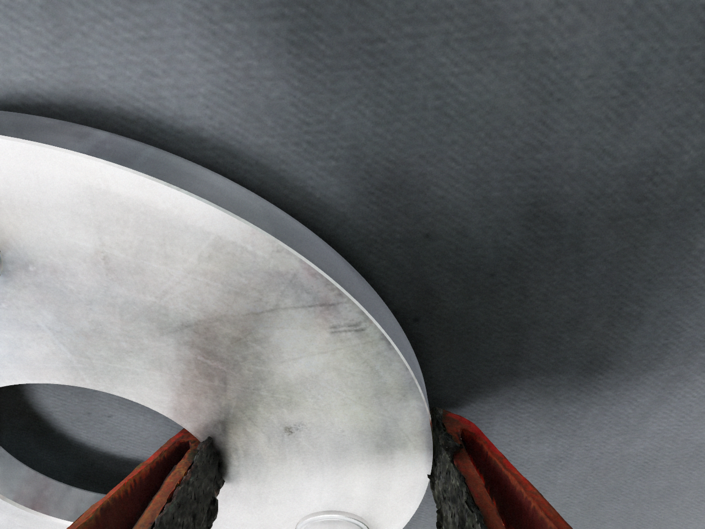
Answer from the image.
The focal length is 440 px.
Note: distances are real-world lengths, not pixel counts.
the spot at pixel [663, 130] / the spot at pixel [682, 269] distance: 30 mm
the spot at pixel [107, 381] depth (from camera): 73 mm
the spot at pixel [107, 381] / the spot at pixel [394, 381] distance: 48 mm
